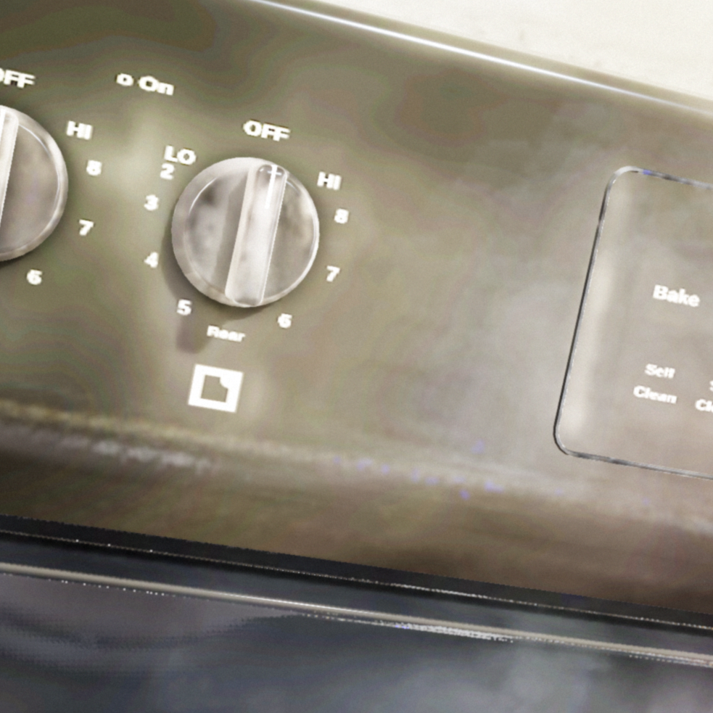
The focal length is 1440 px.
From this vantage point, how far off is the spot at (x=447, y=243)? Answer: 45.4 cm
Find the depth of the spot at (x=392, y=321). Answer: 45.3 cm
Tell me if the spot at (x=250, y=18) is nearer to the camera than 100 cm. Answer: yes
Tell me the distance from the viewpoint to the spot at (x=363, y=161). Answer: 44.4 cm
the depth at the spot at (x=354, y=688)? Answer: 50.7 cm
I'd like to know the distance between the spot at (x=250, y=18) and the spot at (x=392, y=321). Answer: 10.2 cm
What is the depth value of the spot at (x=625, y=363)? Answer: 47.5 cm
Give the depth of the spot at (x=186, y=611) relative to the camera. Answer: 48.1 cm
